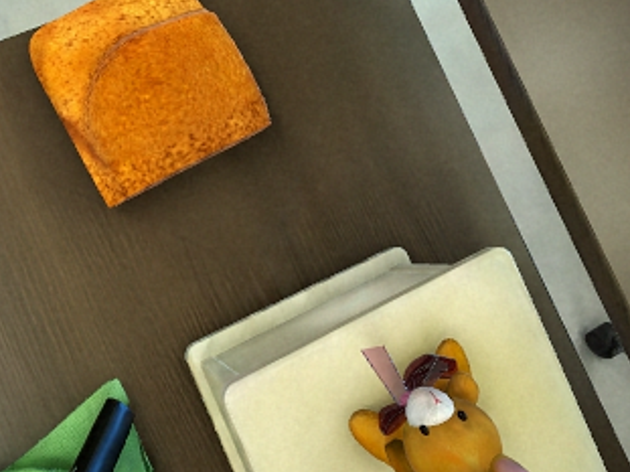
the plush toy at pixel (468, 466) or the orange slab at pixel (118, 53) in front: the plush toy
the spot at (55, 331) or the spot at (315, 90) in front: the spot at (55, 331)
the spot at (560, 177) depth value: 33.3 centimeters
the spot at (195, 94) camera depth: 34.8 centimeters
